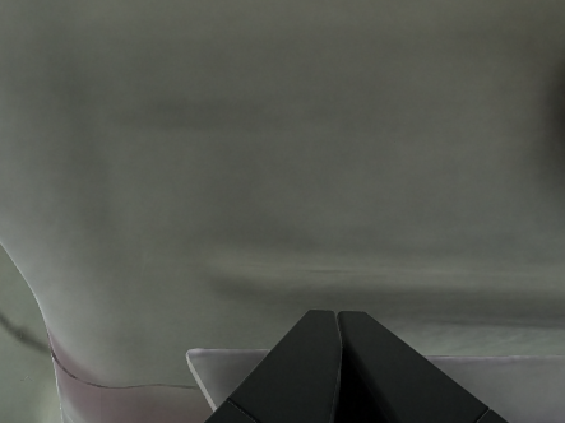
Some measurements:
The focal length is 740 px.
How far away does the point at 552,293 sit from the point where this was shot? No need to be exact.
About 5 inches from the camera.

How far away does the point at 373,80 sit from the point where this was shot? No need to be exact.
About 4 inches from the camera.

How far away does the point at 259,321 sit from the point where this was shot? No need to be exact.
About 5 inches from the camera.

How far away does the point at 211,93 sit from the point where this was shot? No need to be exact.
About 4 inches from the camera.

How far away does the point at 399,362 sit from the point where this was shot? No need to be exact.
About 3 inches from the camera.

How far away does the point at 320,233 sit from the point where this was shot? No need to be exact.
About 5 inches from the camera.

